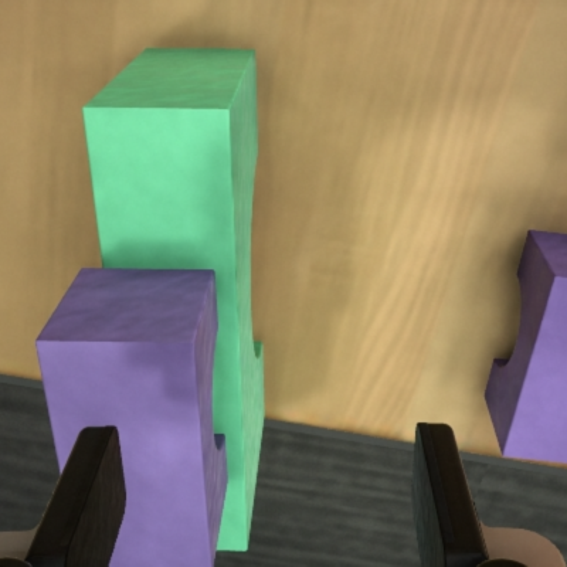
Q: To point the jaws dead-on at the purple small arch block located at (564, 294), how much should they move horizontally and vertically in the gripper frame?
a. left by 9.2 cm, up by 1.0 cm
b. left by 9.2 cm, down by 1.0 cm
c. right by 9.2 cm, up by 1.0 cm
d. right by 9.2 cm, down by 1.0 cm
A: d.
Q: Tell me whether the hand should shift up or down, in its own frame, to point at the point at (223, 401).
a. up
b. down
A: b.
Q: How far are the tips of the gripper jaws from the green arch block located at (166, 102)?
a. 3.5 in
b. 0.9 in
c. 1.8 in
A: a.
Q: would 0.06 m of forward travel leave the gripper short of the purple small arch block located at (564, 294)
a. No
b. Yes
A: b.
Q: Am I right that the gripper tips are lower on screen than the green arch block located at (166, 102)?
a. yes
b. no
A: a.
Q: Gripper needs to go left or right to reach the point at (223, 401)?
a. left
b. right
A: a.
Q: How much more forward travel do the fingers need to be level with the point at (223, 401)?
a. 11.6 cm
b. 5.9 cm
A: b.
